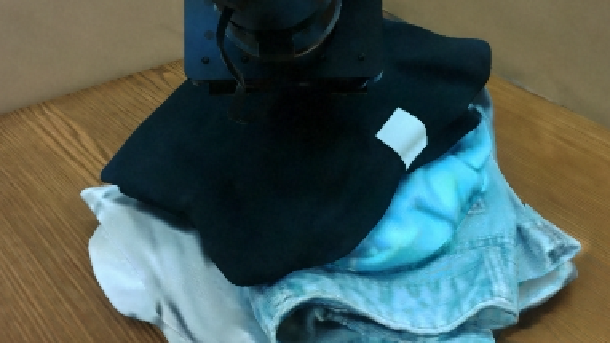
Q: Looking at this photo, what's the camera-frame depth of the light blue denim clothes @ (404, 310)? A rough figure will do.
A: Approximately 46 centimeters.
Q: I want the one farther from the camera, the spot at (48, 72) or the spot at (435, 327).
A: The spot at (48, 72).
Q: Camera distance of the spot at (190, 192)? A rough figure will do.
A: Approximately 47 centimeters.
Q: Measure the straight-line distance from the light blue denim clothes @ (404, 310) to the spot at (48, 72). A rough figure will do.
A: Approximately 49 centimeters.
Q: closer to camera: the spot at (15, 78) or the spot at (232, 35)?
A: The spot at (232, 35).
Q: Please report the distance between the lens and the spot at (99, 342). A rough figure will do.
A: Approximately 53 centimeters.
